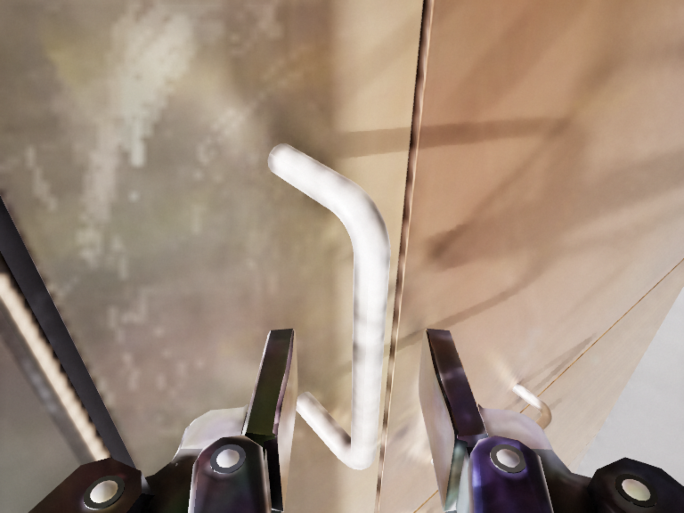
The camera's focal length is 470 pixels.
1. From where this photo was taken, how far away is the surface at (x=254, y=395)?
9.7cm
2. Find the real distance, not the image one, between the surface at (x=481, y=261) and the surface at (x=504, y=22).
10.8cm
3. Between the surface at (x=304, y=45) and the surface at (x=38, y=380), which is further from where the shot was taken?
the surface at (x=304, y=45)
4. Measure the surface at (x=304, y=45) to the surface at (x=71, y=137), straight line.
5.4cm
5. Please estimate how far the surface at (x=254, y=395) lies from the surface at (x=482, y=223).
14.2cm
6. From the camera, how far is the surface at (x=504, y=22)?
15.1cm
